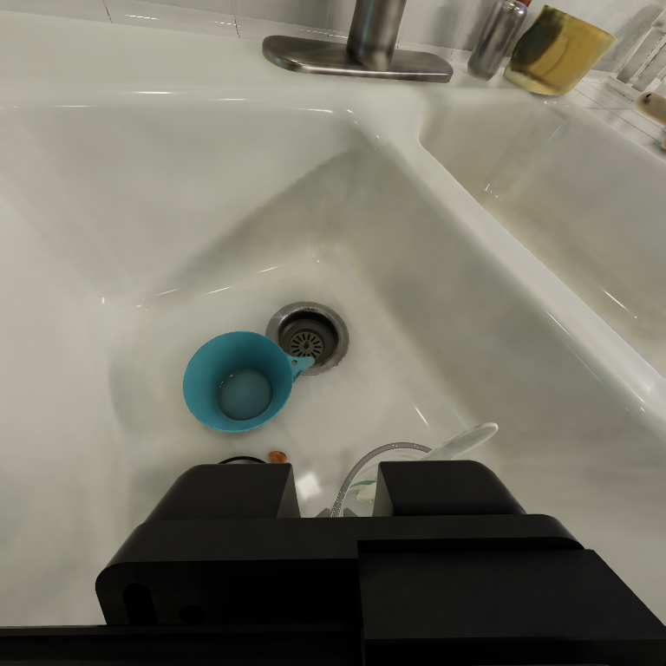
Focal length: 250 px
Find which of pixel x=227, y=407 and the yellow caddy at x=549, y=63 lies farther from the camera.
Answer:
The yellow caddy at x=549, y=63
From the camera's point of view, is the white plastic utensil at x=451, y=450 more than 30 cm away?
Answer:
No
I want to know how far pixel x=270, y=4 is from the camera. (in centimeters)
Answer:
~25.8 cm
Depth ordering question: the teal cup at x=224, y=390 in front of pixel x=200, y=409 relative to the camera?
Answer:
No
